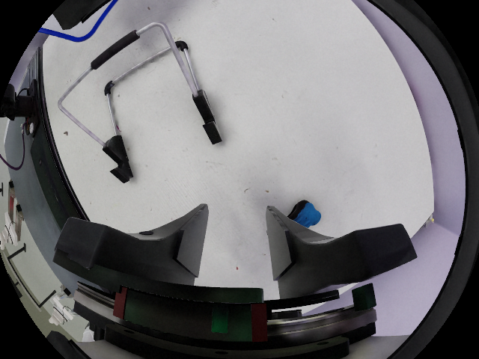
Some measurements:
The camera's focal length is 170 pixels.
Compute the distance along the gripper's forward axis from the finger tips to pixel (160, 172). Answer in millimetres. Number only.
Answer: 82
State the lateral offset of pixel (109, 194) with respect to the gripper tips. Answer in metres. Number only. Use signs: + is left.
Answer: 0.229
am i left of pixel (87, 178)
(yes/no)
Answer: No.
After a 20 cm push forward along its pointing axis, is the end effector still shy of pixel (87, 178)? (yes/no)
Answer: No.
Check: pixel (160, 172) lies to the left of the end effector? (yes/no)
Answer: Yes.
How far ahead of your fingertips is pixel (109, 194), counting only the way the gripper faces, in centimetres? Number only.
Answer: 6.1
